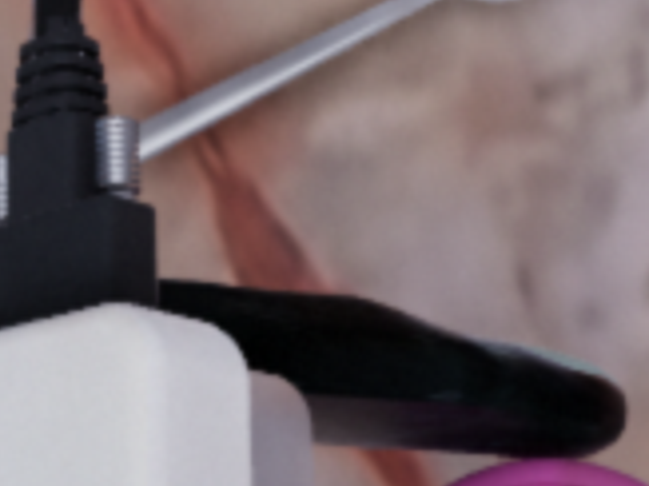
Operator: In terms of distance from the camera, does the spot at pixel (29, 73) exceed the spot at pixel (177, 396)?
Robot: yep
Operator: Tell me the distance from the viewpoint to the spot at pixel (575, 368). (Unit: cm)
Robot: about 28.2cm
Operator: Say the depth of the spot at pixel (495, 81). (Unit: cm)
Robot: about 43.7cm
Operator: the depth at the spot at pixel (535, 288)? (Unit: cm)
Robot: about 43.5cm
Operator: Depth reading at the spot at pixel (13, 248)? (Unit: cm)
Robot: about 19.3cm
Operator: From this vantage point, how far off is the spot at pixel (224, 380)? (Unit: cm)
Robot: about 17.4cm
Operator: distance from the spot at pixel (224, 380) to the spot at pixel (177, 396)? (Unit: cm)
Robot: about 0.7cm
